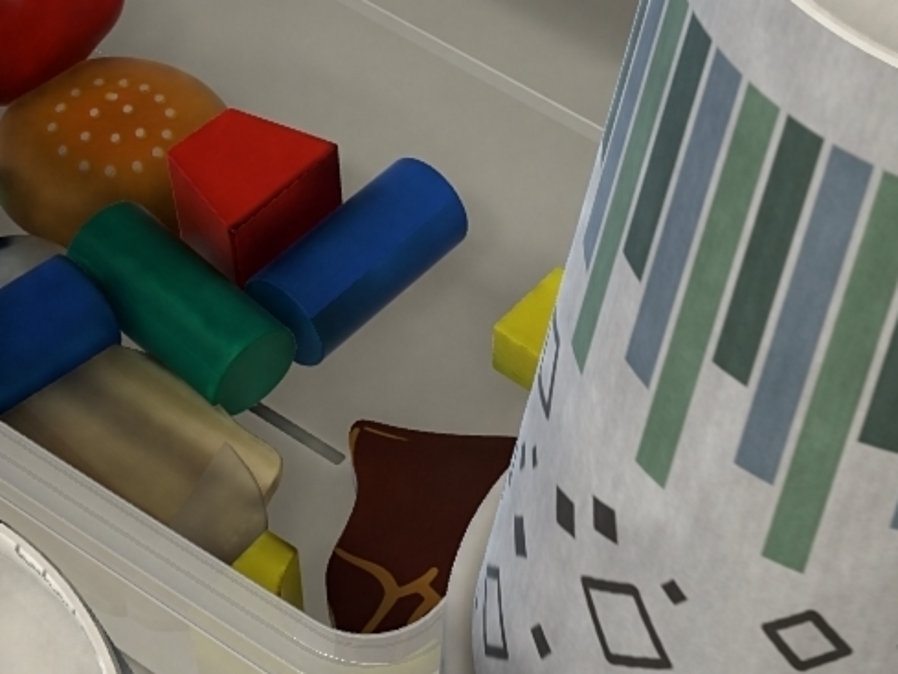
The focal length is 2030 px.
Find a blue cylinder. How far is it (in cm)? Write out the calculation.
Pixel: (331, 283)
Endpoints: (327, 216), (394, 299)
Apparent span = √((394 − 327)² + (299 − 216)²) = 107 px
Actual span ≈ 2.8 cm
Depth = focal length × actual span / apparent span = 2030 × 2.8 / 107 = 53.1 cm
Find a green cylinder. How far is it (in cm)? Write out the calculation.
Pixel: (186, 300)
Endpoints: (80, 226), (273, 388)
Apparent span = √((273 − 80)² + (388 − 226)²) = 252 px
Actual span ≈ 6.6 cm
Depth = focal length × actual span / apparent span = 2030 × 6.6 / 252 = 53.2 cm
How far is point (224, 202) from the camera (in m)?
0.531
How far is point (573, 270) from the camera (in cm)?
19.4
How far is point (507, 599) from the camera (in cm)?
22.5
